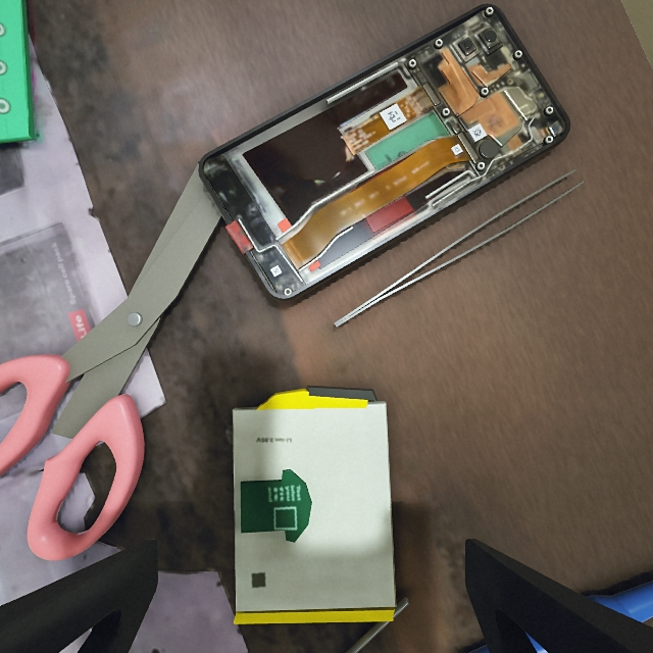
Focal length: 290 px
the disassembled black smartphone located at (373, 179) camera distance: 5.1 inches
the pink scissors located at (103, 371) z-depth: 5.2 inches
depth of the point at (194, 448): 5.3 inches
the point at (230, 586) z distance from camera: 5.2 inches
the point at (284, 222) range from camera: 5.0 inches
the point at (548, 121) range from camera: 5.2 inches
depth of the point at (231, 581): 5.2 inches
Distance (the pink scissors located at (103, 371), the point at (230, 586)): 4.5 inches
